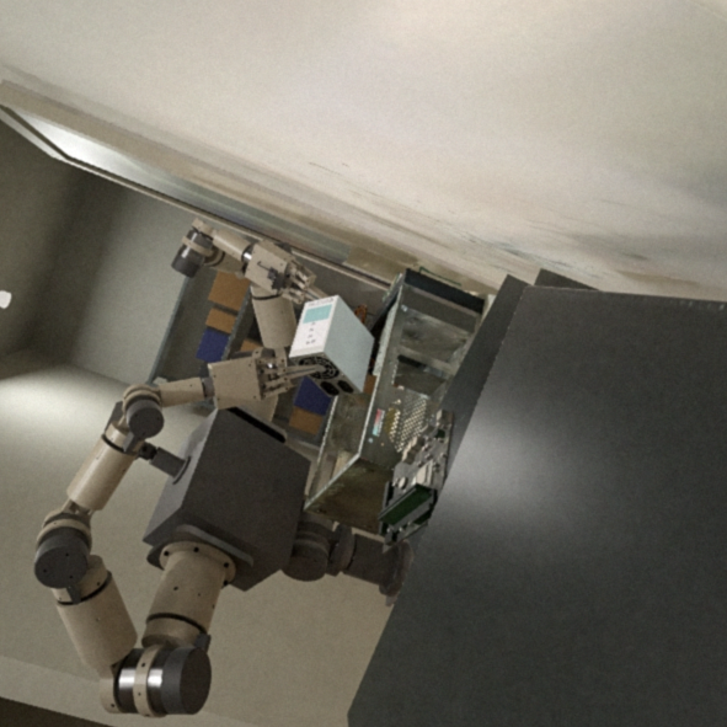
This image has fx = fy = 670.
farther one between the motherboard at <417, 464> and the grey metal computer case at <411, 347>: The grey metal computer case
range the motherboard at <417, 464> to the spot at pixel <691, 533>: 68.4 centimetres
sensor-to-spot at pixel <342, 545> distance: 154.1 centimetres
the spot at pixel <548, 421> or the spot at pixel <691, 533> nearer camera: The spot at pixel <691, 533>
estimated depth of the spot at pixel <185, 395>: 118.4 centimetres
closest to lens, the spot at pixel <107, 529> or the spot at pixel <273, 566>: The spot at pixel <273, 566>
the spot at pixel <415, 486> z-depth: 90.8 centimetres
